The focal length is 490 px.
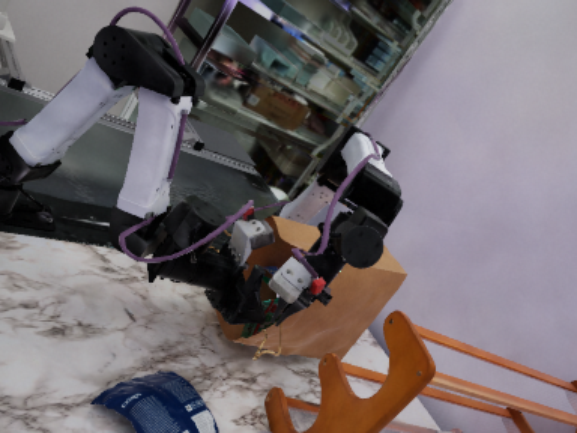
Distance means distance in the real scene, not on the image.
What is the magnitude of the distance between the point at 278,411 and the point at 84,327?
324 millimetres

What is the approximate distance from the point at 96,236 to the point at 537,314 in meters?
0.905

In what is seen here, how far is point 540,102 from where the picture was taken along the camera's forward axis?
110.3 cm

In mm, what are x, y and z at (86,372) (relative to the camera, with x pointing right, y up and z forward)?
(-274, -211, 674)

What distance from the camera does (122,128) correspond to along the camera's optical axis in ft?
4.457

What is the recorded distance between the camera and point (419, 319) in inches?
47.52

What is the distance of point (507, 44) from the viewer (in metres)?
1.190

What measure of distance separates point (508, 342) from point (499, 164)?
410 mm

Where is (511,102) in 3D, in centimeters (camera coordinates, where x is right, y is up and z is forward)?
(53.7, 27.3, 115.1)

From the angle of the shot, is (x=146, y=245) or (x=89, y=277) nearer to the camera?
(x=146, y=245)

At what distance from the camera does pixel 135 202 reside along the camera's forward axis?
69.6 centimetres

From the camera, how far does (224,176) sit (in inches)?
59.52

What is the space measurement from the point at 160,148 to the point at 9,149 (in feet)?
0.779

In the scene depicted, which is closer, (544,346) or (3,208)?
(3,208)

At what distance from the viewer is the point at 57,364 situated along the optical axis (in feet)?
2.159

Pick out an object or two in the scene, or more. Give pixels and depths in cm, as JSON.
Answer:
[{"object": "blue snack bag", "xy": [166, 396], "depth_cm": 65.4}]

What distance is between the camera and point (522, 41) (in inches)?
45.81

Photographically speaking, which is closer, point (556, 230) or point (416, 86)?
point (556, 230)
